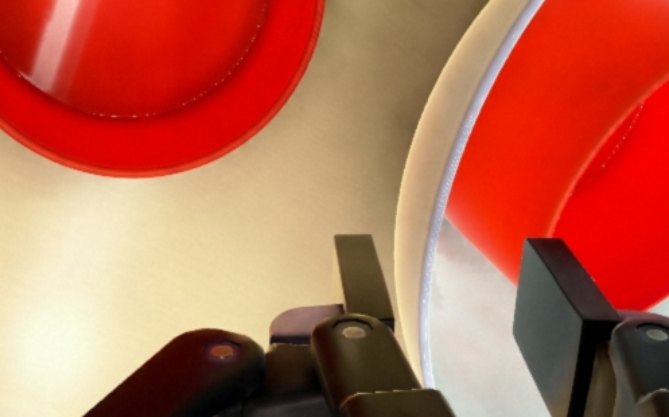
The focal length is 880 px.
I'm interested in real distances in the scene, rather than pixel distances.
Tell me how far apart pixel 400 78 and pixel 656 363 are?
0.147 metres

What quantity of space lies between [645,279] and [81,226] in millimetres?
162

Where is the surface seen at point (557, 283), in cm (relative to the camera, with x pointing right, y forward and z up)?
(3.7, 14.9, -1.3)

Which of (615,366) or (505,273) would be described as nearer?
(615,366)

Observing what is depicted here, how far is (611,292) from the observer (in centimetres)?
26.0

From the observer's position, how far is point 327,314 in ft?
0.459

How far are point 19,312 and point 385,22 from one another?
0.405 feet

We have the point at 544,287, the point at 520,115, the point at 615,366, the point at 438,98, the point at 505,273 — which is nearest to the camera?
the point at 615,366

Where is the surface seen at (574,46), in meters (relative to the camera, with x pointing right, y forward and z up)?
(0.056, 0.211, 0.038)

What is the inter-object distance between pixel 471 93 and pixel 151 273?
4.05 inches

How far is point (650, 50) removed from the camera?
20.2 cm

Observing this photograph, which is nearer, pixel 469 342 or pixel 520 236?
pixel 520 236

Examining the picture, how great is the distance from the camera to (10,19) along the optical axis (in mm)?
188

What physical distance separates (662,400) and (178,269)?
153mm

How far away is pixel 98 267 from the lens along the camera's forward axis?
22.1 cm

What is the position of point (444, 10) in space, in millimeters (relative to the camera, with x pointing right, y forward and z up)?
(31, 252, 56)

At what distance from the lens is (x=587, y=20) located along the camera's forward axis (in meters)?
0.214

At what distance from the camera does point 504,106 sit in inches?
8.52

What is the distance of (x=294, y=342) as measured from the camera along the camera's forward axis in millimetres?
133

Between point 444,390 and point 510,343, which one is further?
point 510,343

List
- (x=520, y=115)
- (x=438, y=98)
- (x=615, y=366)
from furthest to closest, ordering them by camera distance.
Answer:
(x=520, y=115) → (x=438, y=98) → (x=615, y=366)

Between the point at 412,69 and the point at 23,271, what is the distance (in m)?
0.120

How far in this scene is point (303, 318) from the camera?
138 millimetres
